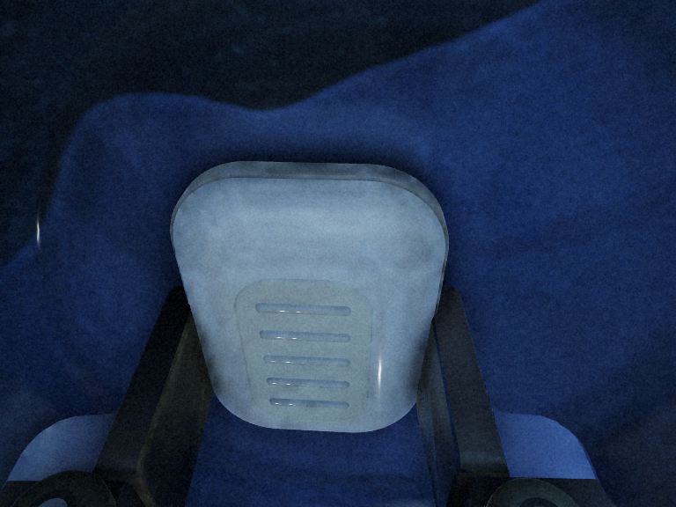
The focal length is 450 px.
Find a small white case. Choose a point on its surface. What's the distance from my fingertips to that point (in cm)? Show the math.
Where the fingertips would meet: at (316, 313), depth ≈ 9.6 cm
Small white case: at (285, 277), depth ≈ 6.6 cm
Ahead = object depth − fingertip depth = 6.6 − 9.6 = -3.0 cm
Right of the fingertips ≈ -0.3 cm
Down from the fingertips ≈ -0.9 cm
Straight-line distance = √(ahead² + right² + down²) = √((-3.0)² + (-0.3)² + (-0.9)²) = 3.1 cm
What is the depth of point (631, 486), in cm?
10.5
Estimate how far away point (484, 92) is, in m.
0.070
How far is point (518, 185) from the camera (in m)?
0.081
